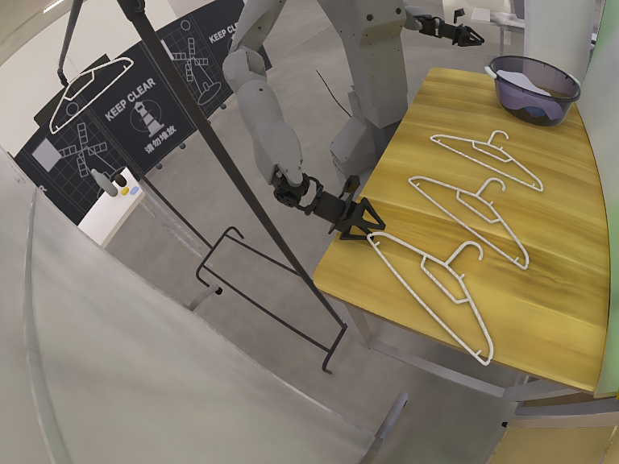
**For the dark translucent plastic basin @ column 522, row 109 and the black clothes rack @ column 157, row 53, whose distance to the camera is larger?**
The dark translucent plastic basin, by depth.

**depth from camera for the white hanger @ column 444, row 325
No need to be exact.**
47cm, roughly.

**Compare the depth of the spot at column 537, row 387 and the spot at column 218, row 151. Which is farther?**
Looks like the spot at column 537, row 387.

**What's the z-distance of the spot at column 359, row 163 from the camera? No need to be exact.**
144cm, roughly.

